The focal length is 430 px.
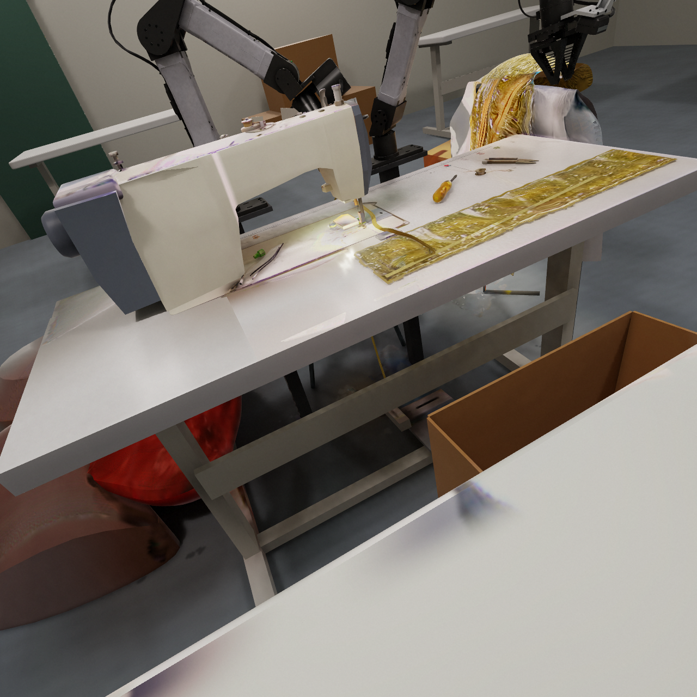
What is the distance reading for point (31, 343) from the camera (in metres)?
1.68

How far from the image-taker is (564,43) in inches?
32.17

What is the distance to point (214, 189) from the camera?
696mm

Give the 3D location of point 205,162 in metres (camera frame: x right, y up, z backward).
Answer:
(-0.225, 0.292, -0.677)

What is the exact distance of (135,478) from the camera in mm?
1121

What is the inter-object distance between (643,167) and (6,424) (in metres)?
2.03

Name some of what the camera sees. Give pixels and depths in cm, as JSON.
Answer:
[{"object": "white sewing machine", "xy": [148, 213], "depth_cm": 67.1}, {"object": "gold fabric strip", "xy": [441, 249], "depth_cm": 70.3}]

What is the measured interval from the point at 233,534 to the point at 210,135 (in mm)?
921

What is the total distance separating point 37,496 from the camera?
106.8 centimetres

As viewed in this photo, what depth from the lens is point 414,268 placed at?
68.1 centimetres

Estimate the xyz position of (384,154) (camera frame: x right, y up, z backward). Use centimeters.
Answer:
(9.7, 51.8, -114.9)

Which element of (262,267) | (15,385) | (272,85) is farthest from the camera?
(15,385)

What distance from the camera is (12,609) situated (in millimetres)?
1091

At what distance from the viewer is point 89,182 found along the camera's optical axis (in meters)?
0.65

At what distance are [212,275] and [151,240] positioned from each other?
0.375 feet

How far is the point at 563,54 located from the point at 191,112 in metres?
0.76

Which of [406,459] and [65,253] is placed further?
[406,459]

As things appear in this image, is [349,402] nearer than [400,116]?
Yes
